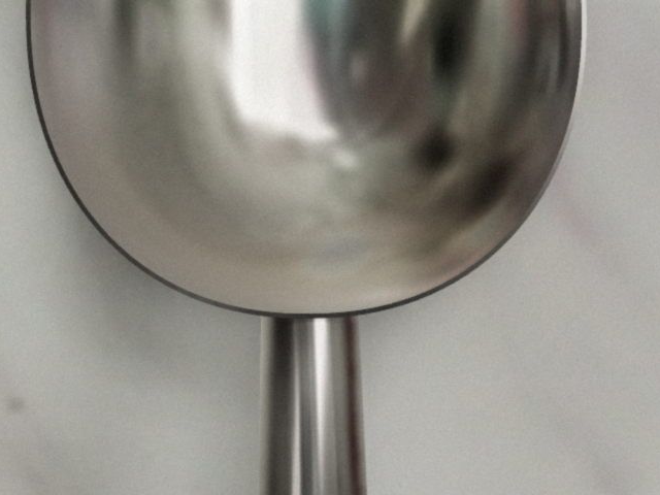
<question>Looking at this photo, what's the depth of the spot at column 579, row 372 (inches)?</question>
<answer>8.2 in</answer>
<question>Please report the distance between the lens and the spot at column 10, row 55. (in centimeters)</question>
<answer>18.8 cm</answer>
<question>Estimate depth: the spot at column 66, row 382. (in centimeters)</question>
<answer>19.1 cm</answer>
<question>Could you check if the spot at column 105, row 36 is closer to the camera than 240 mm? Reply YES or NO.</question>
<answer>YES</answer>
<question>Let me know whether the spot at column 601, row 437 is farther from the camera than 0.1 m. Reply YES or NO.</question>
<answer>YES</answer>
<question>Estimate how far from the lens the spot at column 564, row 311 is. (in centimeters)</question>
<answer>20.8 cm</answer>
